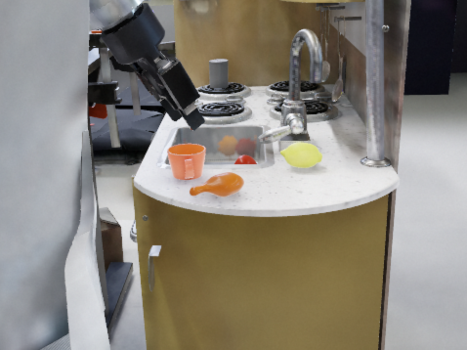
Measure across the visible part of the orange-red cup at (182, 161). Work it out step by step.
Actual span ~ 5.2 cm
Edges: (169, 161), (204, 161)
Apparent span = 204 - 169 = 35 px
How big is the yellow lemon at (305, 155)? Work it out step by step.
Actual span ~ 6.0 cm
Edges: (281, 155), (322, 155)
Apparent span = 322 - 281 = 41 px
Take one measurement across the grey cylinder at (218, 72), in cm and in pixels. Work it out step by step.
Actual span ~ 6.9 cm
Edges: (218, 58), (218, 88)
Apparent span = 88 - 58 = 30 px
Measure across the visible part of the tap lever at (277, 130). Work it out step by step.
Actual span ~ 7.7 cm
Edges: (257, 137), (303, 122)
Apparent span = sqrt((303 - 257)**2 + (137 - 122)**2) = 48 px
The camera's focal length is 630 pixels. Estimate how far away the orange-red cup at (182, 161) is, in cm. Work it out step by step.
Depth = focal length * actual span / apparent span = 630 * 5.2 / 35 = 93.6 cm
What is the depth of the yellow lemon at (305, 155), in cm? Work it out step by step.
Depth = focal length * actual span / apparent span = 630 * 6.0 / 41 = 92.2 cm
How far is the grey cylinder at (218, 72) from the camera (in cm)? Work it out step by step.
Depth = focal length * actual span / apparent span = 630 * 6.9 / 30 = 144.9 cm
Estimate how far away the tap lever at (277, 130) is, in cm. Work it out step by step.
Depth = focal length * actual span / apparent span = 630 * 7.7 / 48 = 101.1 cm
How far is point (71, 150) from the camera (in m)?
0.658
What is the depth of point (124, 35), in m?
0.771
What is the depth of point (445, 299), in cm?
161.5
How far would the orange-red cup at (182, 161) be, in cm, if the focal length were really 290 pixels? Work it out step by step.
Depth = focal length * actual span / apparent span = 290 * 5.2 / 35 = 43.1 cm
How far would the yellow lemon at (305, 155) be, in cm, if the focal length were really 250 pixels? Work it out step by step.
Depth = focal length * actual span / apparent span = 250 * 6.0 / 41 = 36.6 cm
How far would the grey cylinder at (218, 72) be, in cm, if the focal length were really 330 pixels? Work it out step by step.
Depth = focal length * actual span / apparent span = 330 * 6.9 / 30 = 75.9 cm
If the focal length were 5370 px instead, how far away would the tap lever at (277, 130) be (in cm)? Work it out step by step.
Depth = focal length * actual span / apparent span = 5370 * 7.7 / 48 = 861.4 cm
